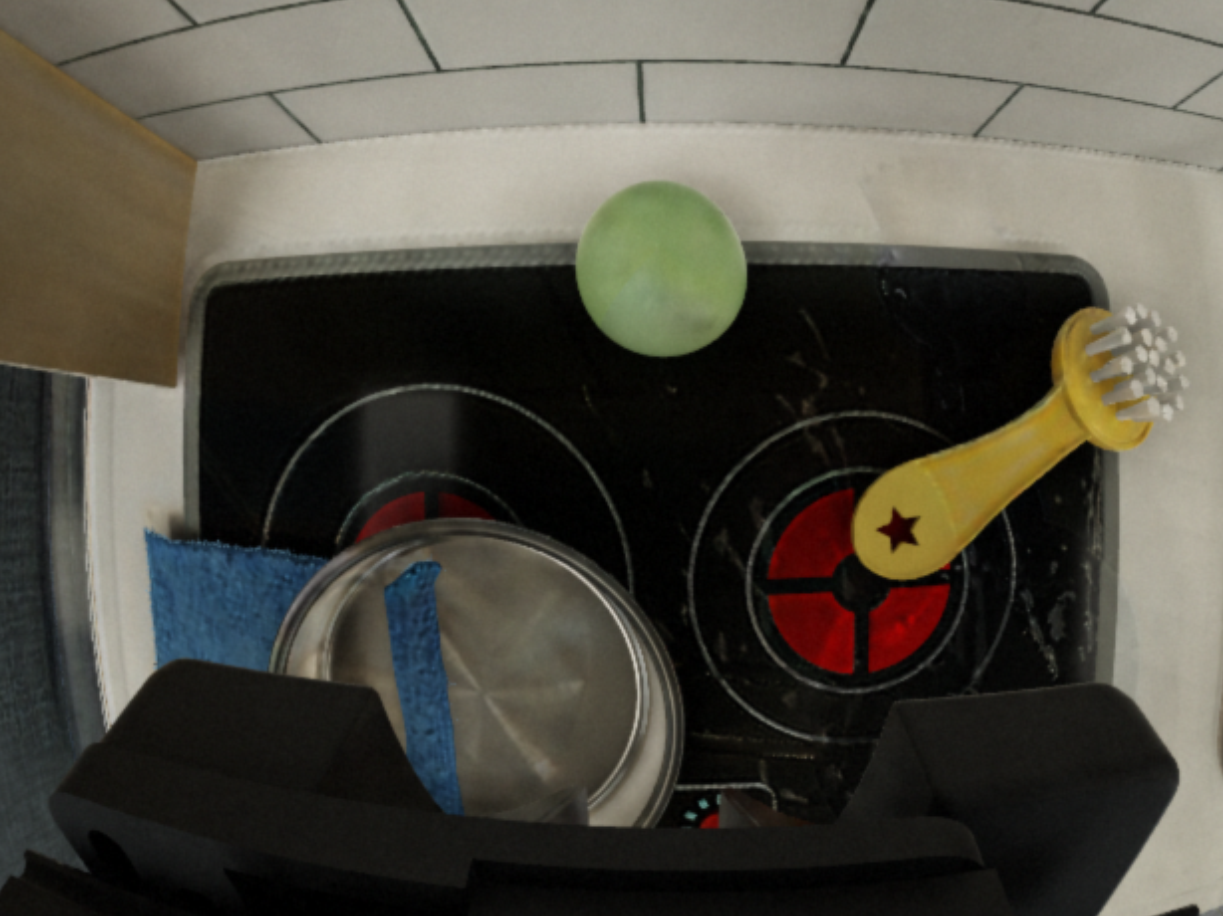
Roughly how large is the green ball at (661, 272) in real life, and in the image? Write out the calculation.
Actual span ≈ 4.0 cm
Endpoints: (632, 185), (688, 352)
Span in pixels = sqrt((688 - 632)^2 + (352 - 185)^2) = 176 px
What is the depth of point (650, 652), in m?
0.164
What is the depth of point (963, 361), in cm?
20.1
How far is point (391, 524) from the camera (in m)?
0.189
